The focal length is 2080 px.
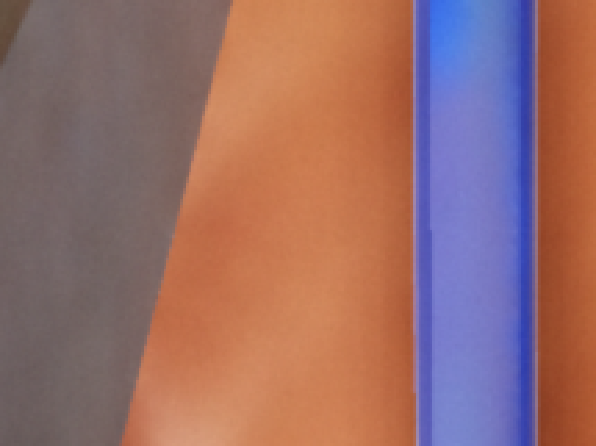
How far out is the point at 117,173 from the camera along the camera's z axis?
0.255 feet

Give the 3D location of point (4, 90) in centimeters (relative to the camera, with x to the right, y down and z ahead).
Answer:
(-0.8, -0.4, 5.9)

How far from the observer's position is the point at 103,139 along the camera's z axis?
0.246ft

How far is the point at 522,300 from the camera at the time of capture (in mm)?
156

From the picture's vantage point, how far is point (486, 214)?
0.154 meters

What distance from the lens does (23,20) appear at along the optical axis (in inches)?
2.45

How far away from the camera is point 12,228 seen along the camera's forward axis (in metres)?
0.060

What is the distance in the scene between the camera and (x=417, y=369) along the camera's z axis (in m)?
0.159

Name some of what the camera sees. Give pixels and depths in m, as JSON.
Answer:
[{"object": "blue pen", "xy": [483, 126], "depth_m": 0.153}]

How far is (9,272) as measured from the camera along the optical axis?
0.060 m
